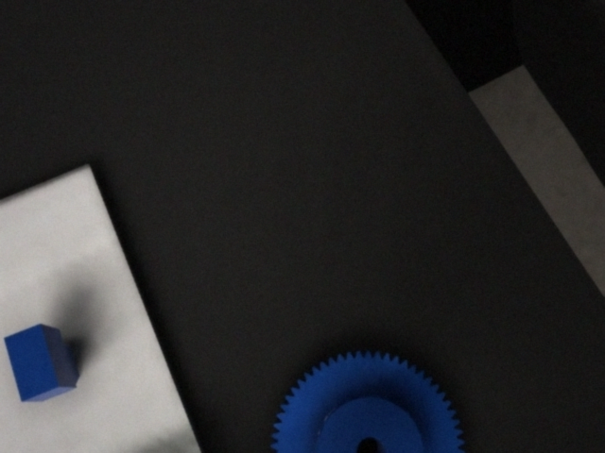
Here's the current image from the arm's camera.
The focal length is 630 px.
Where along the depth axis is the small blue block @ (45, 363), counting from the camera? 18.9 cm
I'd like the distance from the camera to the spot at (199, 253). 23.1 cm
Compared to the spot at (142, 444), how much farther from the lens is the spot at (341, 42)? 4.7 cm
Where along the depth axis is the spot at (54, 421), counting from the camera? 20.9 cm
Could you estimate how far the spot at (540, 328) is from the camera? 22.3 cm
